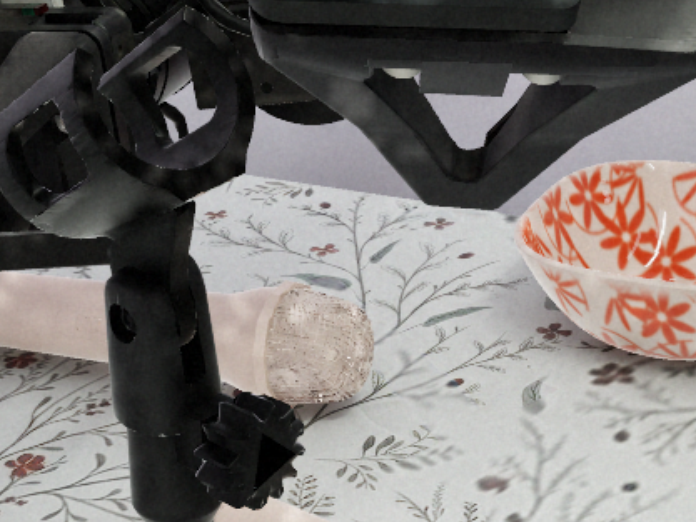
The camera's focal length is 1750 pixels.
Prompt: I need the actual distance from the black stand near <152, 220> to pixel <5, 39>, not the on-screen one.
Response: 14 centimetres

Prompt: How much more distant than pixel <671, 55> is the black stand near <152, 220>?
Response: 13 centimetres

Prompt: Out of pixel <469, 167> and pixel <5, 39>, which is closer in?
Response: pixel <469, 167>

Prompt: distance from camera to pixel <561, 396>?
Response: 70 centimetres

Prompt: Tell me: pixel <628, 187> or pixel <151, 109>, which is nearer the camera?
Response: pixel <151, 109>

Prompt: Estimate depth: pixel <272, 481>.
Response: 39 centimetres

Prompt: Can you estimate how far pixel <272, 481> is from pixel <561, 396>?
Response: 33 centimetres

